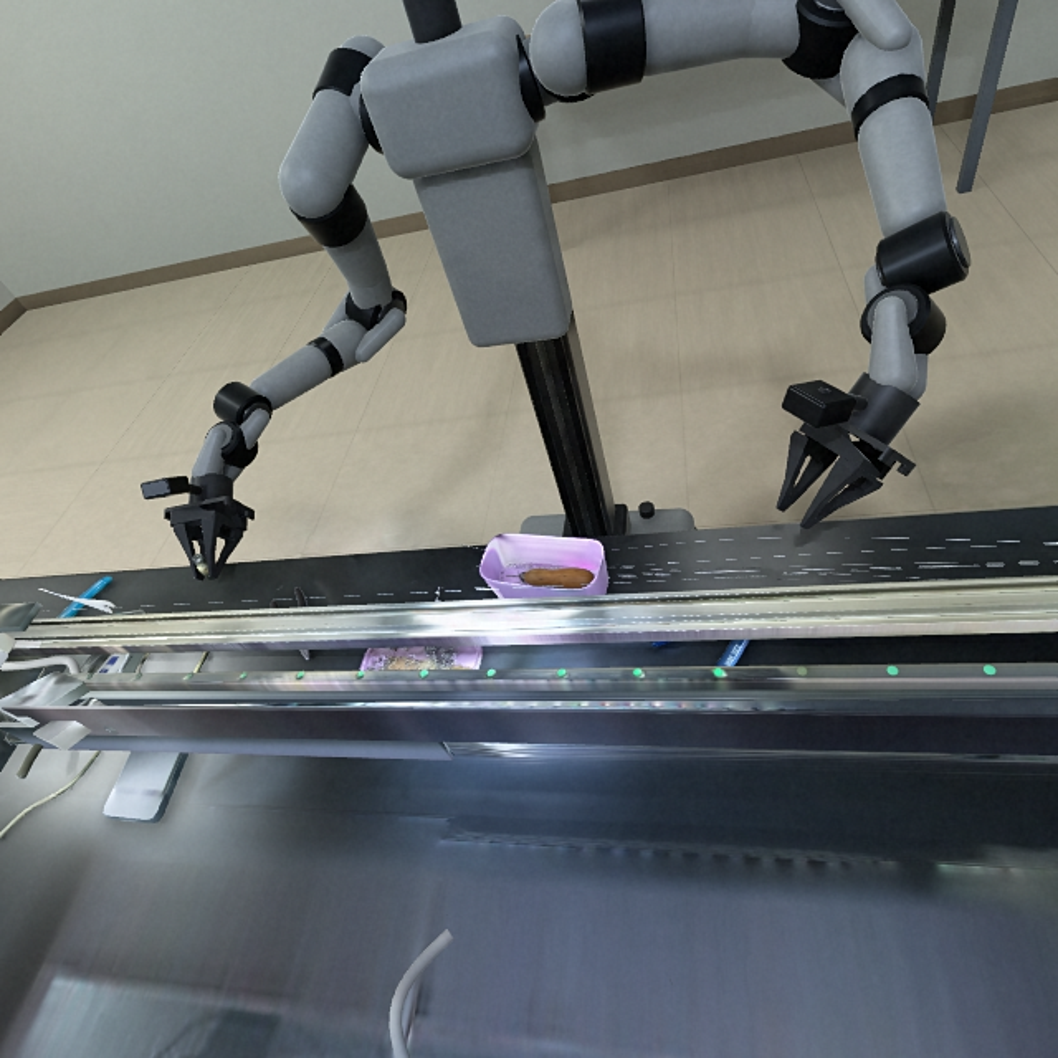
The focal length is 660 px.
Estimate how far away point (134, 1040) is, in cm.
56.8
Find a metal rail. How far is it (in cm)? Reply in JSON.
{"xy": [609, 619], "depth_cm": 60.8}
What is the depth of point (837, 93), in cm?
68.3
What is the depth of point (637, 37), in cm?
65.1
